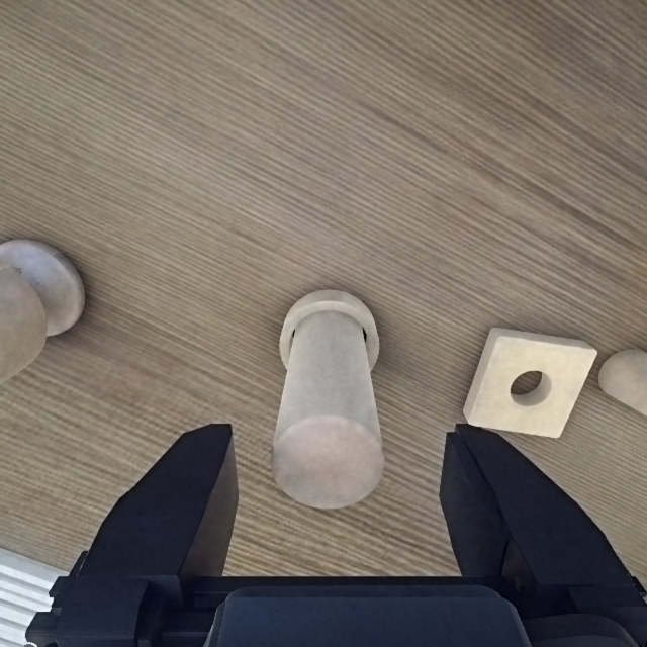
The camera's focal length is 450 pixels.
For the wooden cylinder @ (349,448) and the wooden ring @ (327,299), which is farther from the camera? Answer: The wooden ring
What's the length of the vector from pixel (382,490) to the square wooden block @ (563,376)? In cm, please. Answer: 10.4 centimetres
If I'm looking through this camera, how far away is the square wooden block @ (563,376)? In cm, please. Answer: 19.1 centimetres
I want to know how far pixel (88,588) is from the camera. In cm, please. Answer: 6.7 centimetres
I need to know which of pixel (0,279) and pixel (173,498) is farther from the camera. Answer: Pixel (0,279)
For pixel (382,490) and pixel (340,493), which is farther from the camera? Answer: Pixel (382,490)
What's the range from the camera to pixel (10,34)? In cm, please. Answer: 15.8 centimetres
